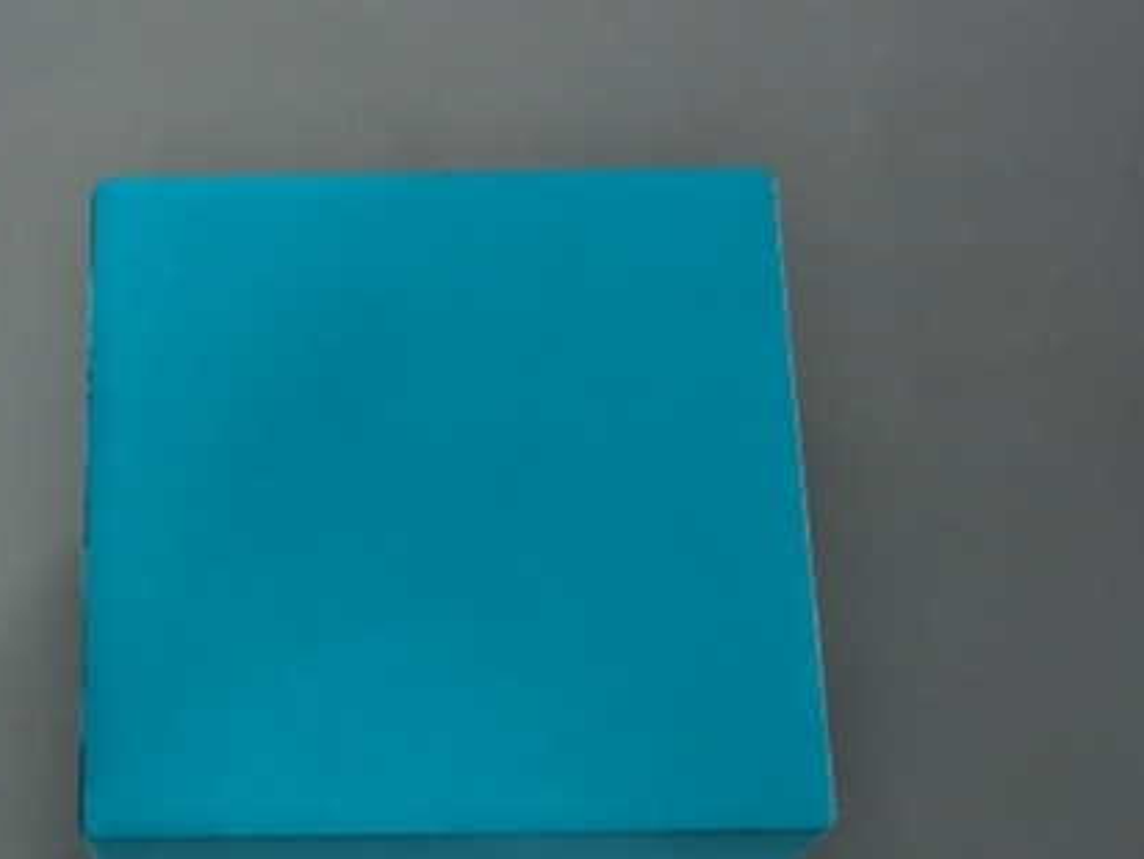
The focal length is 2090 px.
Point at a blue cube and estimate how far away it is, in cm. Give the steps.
Pixel: (538, 594)
Edge pixels: (83, 575), (811, 563)
Apparent size = √((811 - 83)² + (575 - 563)²) = 728 px
Physical size ≈ 3.9 cm
Distance from the camera = focal length × physical size / apparent size = 2090 × 3.9 / 728 = 11.2 cm
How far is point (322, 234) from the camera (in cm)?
12.0
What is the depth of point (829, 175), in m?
0.166
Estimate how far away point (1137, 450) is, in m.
0.159
